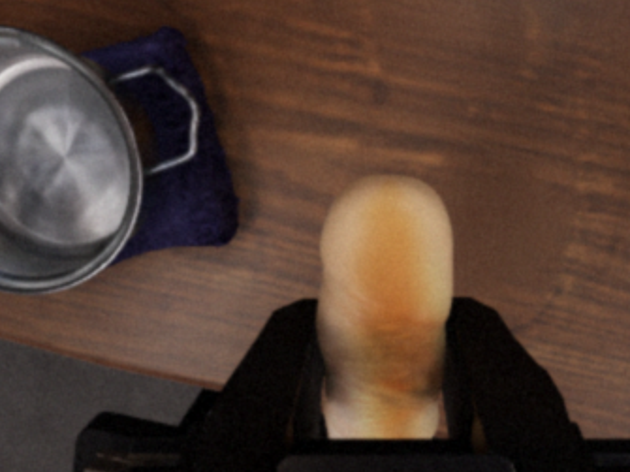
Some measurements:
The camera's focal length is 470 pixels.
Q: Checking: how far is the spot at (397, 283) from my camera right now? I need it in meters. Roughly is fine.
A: Its depth is about 0.10 m.
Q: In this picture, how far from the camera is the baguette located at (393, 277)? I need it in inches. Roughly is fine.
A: The baguette located at (393, 277) sits about 4 in away.
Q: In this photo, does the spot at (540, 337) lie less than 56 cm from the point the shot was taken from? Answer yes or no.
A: Yes
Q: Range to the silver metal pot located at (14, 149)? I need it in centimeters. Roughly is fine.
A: The camera is 22 cm from the silver metal pot located at (14, 149).
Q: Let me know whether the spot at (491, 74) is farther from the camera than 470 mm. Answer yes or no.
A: No
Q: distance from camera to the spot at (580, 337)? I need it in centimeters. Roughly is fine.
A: About 23 cm.
